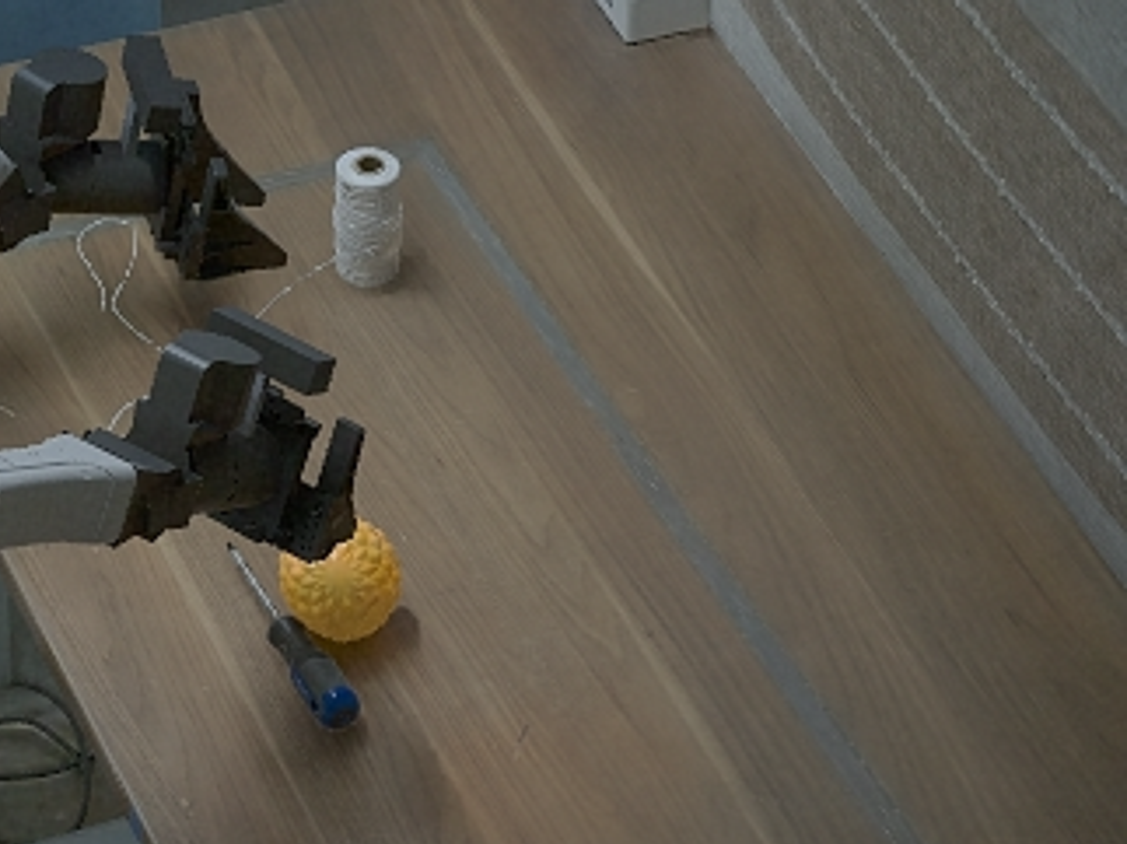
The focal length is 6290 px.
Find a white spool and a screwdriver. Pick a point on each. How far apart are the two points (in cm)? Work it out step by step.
White spool: at (376, 208), depth ≈ 472.3 cm
Screwdriver: at (323, 695), depth ≈ 438.1 cm
Difference across the image ≈ 36.1 cm
Depth difference = 472.3 − 438.1 = 34.2 cm
Distance = √(difference across the image² + depth difference²) = √(36.1² + 34.2²) = 49.7 cm
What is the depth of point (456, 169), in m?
4.884
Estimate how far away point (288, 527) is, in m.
4.281
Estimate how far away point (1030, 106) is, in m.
4.445
